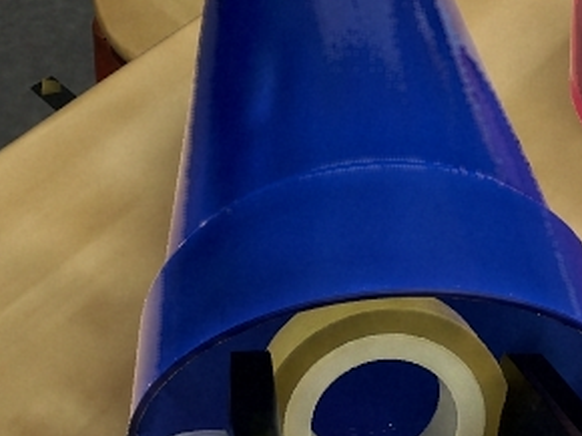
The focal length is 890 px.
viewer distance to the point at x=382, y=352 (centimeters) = 16
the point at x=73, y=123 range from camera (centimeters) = 27
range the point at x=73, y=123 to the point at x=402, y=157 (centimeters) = 15
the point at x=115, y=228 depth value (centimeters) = 24
